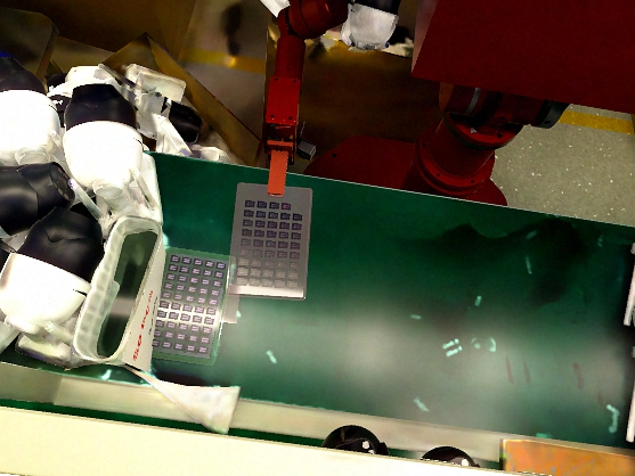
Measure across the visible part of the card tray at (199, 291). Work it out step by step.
Actual span ≈ 16.8 cm
Edges: (189, 363), (206, 251)
Span in the image = √((206 − 189)² + (363 − 251)²) = 113 px
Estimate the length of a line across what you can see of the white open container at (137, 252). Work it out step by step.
Actual span ≈ 21.4 cm
Edges: (108, 364), (137, 216)
Span in the image = √((137 − 108)² + (364 − 216)²) = 151 px
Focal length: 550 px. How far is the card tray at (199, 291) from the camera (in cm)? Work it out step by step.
Depth = focal length × actual span / span in the image = 550 × 16.8 / 113 = 81.8 cm
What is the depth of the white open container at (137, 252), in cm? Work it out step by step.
Depth = focal length × actual span / span in the image = 550 × 21.4 / 151 = 77.9 cm
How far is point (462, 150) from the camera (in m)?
0.858
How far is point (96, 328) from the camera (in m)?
0.779
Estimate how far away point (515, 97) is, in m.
0.709
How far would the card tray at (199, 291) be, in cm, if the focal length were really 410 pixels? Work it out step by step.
Depth = focal length × actual span / span in the image = 410 × 16.8 / 113 = 61.0 cm
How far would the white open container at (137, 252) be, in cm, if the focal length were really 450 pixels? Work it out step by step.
Depth = focal length × actual span / span in the image = 450 × 21.4 / 151 = 63.8 cm
